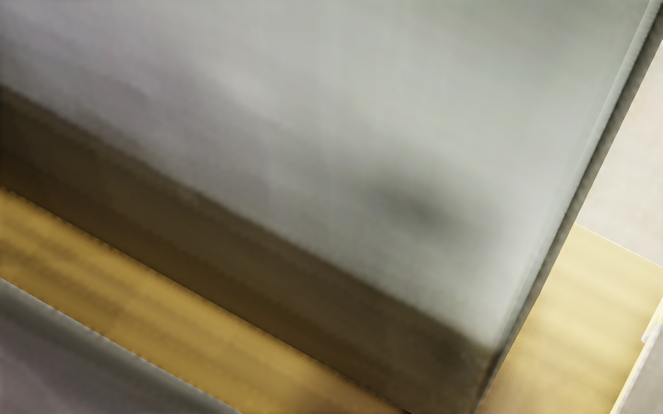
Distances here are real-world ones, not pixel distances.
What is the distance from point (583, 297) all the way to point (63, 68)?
0.212 metres

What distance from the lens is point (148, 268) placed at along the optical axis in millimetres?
440

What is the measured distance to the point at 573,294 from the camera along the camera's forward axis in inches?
17.25

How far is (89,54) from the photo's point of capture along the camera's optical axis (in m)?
0.309

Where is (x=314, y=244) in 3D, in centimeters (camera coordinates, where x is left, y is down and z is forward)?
(0.5, 1.0, 33.5)

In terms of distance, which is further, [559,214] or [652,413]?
[652,413]

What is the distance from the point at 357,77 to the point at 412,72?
0.017 meters

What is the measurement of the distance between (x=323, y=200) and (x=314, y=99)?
0.048m

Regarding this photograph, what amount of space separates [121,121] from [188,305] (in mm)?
115

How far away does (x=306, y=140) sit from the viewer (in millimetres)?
284

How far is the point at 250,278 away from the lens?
387mm

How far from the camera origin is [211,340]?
428mm

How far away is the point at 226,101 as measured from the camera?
0.951 ft

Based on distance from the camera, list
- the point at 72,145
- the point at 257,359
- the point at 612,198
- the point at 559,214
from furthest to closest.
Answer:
1. the point at 612,198
2. the point at 257,359
3. the point at 72,145
4. the point at 559,214

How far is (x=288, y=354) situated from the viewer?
1.397 ft

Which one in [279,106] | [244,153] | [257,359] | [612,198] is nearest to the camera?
[279,106]

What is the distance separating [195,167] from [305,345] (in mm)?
104

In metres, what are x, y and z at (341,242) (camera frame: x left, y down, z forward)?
(-0.003, 0.010, 0.323)

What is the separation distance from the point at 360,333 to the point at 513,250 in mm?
110

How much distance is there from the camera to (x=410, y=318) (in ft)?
1.123

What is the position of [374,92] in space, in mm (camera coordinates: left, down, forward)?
(-9, -24, 249)

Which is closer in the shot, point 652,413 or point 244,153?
point 652,413

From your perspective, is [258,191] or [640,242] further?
[640,242]
